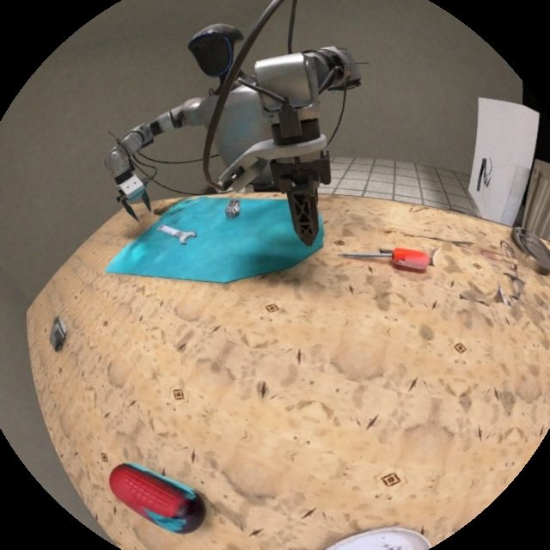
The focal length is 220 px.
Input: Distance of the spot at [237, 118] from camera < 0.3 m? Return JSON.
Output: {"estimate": false}
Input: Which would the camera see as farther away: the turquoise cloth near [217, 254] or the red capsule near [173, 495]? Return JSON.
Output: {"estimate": "turquoise cloth"}
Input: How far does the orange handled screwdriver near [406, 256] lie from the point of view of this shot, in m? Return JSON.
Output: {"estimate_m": 0.245}
